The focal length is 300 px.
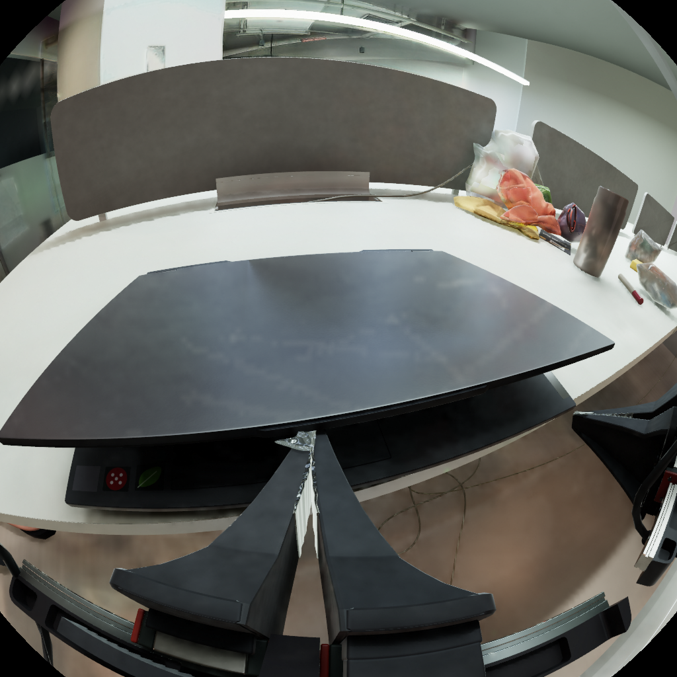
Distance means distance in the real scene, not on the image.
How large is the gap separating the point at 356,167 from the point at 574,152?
38.09 inches

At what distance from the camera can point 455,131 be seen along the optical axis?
2.172ft

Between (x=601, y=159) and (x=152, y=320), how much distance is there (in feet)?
5.529

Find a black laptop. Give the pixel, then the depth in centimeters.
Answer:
[463, 359], 12.9 centimeters

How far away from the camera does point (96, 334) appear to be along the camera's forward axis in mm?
150

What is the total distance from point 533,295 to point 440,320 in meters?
0.119

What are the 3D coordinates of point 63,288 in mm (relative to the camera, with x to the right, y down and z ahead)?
(-403, -73, 303)

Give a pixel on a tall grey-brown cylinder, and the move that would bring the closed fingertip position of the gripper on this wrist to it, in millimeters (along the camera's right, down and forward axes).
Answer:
[603, 215], offset (507, -267, 264)

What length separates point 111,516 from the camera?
0.390 ft

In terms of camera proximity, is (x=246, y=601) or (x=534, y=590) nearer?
(x=246, y=601)

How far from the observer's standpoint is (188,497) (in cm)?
12.3

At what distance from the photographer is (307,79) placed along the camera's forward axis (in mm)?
494

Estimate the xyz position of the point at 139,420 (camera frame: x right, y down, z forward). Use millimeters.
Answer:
(-73, 30, 90)

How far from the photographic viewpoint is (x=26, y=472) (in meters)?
0.117

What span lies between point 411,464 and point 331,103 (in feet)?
2.415

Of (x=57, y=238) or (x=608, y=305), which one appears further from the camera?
(x=57, y=238)

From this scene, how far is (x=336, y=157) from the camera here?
2.118ft

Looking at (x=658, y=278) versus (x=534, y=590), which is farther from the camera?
(x=534, y=590)

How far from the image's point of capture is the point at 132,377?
0.371 feet
